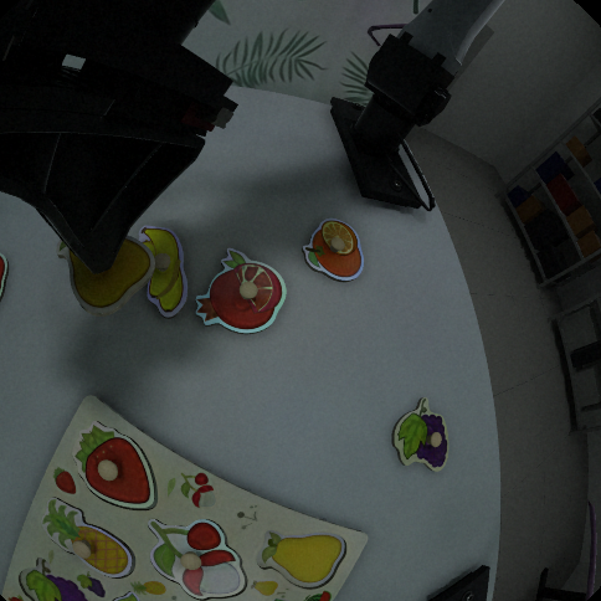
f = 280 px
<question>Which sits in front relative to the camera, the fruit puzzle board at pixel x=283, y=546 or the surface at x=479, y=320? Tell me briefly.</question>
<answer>The fruit puzzle board at pixel x=283, y=546 is nearer.</answer>
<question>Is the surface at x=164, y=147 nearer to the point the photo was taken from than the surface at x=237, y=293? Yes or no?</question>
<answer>yes</answer>
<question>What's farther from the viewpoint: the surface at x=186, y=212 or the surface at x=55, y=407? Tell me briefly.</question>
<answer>It would be the surface at x=186, y=212.</answer>
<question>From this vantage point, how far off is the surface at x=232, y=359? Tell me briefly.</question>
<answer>It's roughly 0.187 m from the lens.</answer>
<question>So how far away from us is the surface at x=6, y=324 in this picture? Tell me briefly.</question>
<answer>0.133 m or so.</answer>
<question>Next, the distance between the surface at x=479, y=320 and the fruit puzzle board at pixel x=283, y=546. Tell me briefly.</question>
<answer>That's roughly 1.631 m.</answer>
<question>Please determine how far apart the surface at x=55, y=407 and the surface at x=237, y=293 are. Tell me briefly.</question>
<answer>Looks like 0.158 m.</answer>
